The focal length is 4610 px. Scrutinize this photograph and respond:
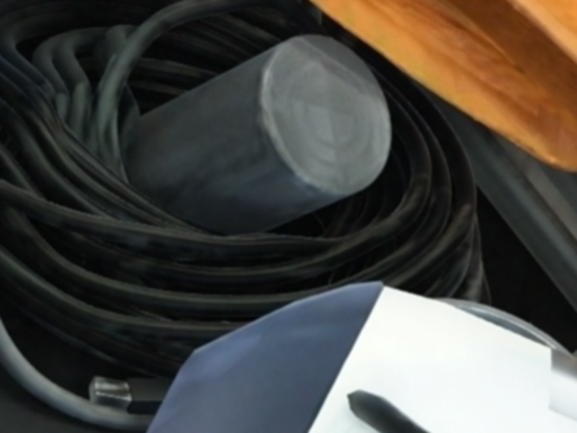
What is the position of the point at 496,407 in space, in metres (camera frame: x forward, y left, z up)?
(0.672, -0.030, -0.028)

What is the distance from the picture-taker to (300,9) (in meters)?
1.222

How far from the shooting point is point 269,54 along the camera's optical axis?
1.184 metres

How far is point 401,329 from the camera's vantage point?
688mm

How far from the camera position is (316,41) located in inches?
46.93

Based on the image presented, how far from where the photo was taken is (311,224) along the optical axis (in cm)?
126.0

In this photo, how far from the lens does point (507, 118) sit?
1.215 m

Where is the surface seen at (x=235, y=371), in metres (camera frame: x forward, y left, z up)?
(0.685, 0.008, -0.023)

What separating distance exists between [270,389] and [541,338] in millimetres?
491

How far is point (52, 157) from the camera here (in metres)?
1.178

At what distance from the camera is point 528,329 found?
116.5 centimetres
